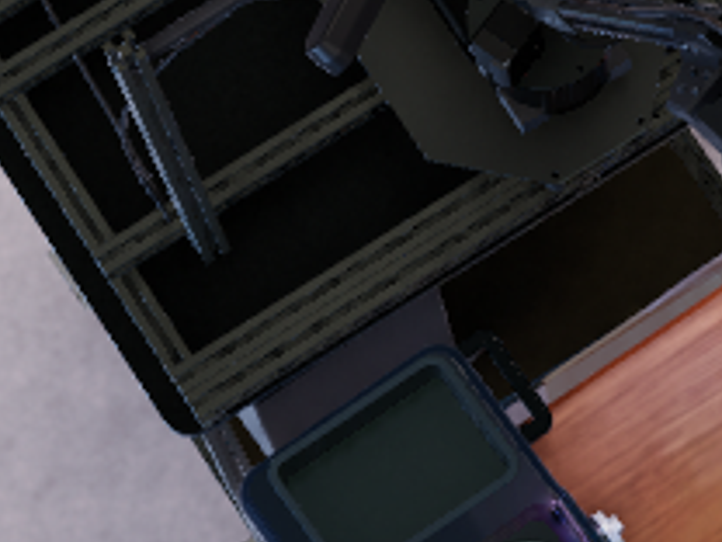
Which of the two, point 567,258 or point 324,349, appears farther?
point 567,258

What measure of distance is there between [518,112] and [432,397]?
19.9 centimetres

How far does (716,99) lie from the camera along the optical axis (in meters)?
3.12

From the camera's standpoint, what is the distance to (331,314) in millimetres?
3462

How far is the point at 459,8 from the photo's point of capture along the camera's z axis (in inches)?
135.09

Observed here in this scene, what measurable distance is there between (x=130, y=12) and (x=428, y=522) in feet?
1.36

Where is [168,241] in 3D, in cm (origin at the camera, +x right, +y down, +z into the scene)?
(-13.0, -2.0, 349.5)

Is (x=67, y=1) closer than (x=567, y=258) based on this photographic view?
Yes

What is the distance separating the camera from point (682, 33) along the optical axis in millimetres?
3140

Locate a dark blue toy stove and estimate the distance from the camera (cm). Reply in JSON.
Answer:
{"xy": [418, 467], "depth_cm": 342.2}

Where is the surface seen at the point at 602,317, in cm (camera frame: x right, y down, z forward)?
(18.7, 3.6, 398.5)

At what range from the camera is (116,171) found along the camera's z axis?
11.616 ft

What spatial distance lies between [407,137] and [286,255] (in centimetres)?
11.7

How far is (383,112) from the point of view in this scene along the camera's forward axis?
3.53 meters

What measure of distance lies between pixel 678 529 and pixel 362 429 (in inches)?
8.72

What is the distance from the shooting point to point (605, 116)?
3.46 meters

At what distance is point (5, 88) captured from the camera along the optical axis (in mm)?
3522
